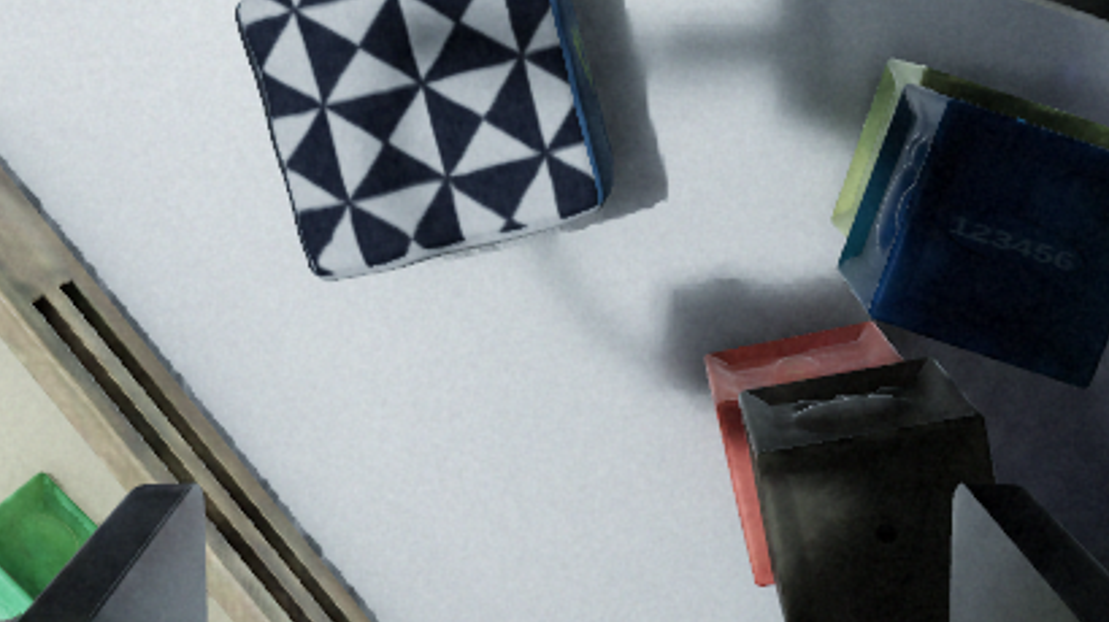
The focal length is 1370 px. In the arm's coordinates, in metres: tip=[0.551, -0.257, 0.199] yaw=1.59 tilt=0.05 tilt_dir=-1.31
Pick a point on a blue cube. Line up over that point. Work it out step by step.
Blue cube: at (1031, 244)
Spot straight below the gripper: (604, 182)
Error right in the picture: about 0.099 m
Error up in the picture: about 0.001 m
Picture right, in the arm's axes = (cos(yaw), sin(yaw)) = (cos(1.59), sin(1.59)) = (-0.019, 1.000)
Picture up, in the arm's axes = (-sin(yaw), cos(yaw)) = (-1.000, -0.019)
Move = error right * picture right + error up * picture up = 0.099 * (-0.019, 1.000) + 0.001 * (-1.000, -0.019) = (-0.003, 0.099) m
Goal = tip + move = (0.551, -0.257) + (-0.003, 0.099) = (0.548, -0.158) m
Distance to move = sqrt((-0.003)^2 + 0.099^2) = 0.099 m
Lined up to begin with (within 0.02 m)? 0.099 >= 0.02, so no
